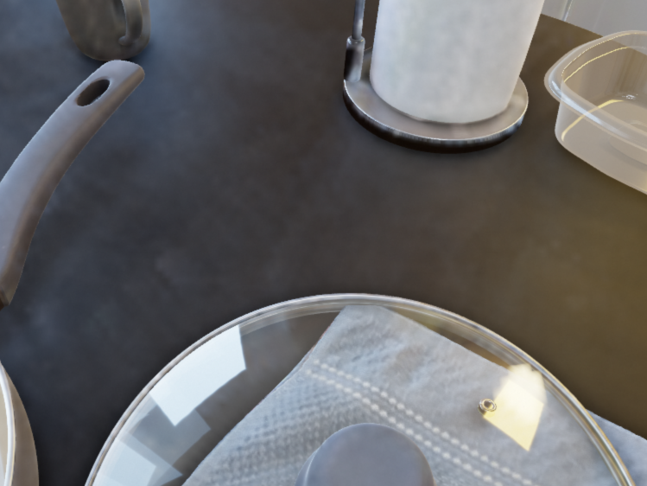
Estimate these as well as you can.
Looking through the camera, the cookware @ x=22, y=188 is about 0.329 m away.
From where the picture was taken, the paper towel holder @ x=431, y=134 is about 0.479 m away.
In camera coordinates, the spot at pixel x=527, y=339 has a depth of 0.360 m.
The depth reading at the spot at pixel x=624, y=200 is 0.453 m.
